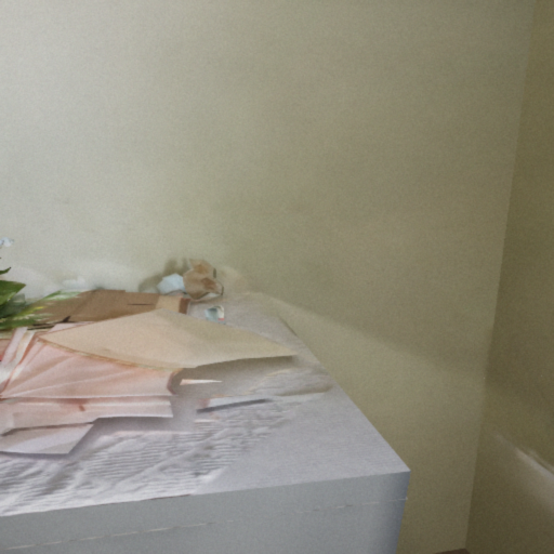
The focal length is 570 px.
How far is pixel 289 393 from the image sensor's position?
28.32 inches

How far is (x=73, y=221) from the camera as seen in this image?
1.113 meters

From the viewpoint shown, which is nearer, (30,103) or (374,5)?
(30,103)

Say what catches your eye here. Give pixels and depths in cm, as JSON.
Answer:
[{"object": "beige wrapping sheet", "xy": [187, 350], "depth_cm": 77.5}]

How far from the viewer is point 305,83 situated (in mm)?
1187

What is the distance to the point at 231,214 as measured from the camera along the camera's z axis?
3.934 feet

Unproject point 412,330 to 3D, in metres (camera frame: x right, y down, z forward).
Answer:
(0.329, 0.130, 1.385)

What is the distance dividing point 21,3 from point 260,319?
2.312 ft

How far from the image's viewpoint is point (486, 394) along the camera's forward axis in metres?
1.481

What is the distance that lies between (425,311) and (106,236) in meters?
0.760

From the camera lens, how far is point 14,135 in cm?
105.4

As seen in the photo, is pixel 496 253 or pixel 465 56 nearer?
pixel 465 56

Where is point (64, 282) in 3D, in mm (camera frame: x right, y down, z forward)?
(-422, 12, 1133)

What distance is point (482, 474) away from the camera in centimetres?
150.3

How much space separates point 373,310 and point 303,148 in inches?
16.17

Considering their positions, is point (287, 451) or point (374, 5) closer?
point (287, 451)

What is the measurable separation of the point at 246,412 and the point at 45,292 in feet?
2.104

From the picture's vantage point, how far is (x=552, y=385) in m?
1.261
